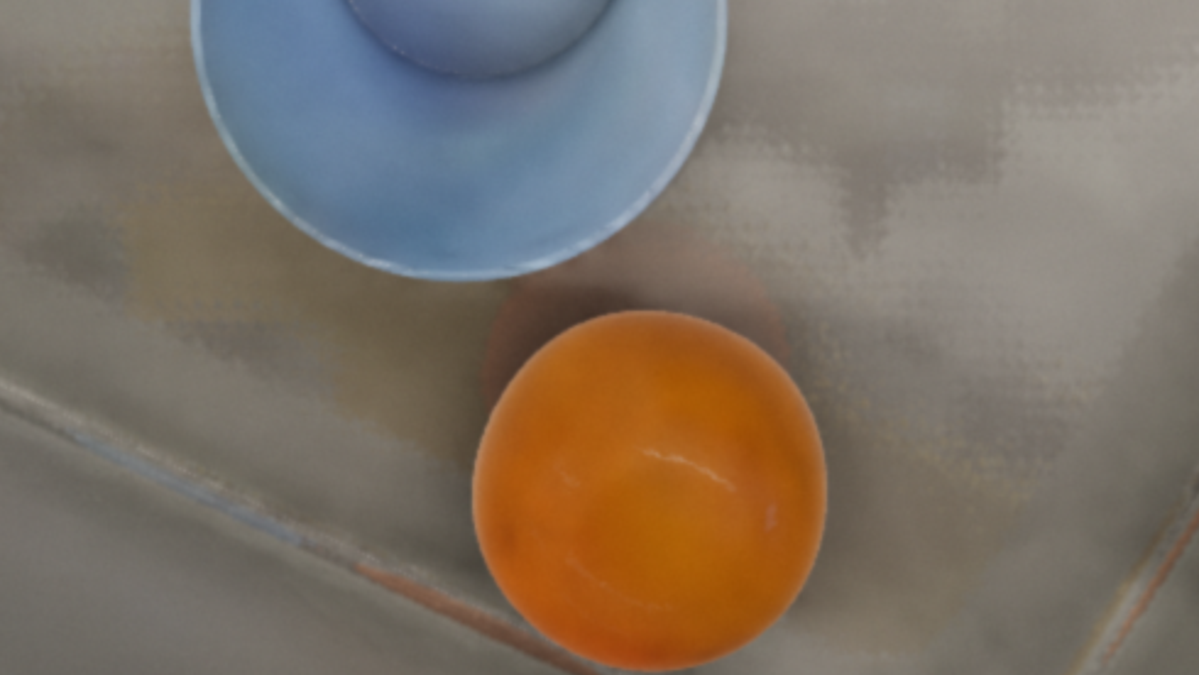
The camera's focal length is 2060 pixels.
Input: To grasp the orange ball, what opening width is needed, in mm?
Output: It's about 40 mm across.
Input: Depth reading at the orange ball, in mm?
Output: Somewhere near 229 mm.
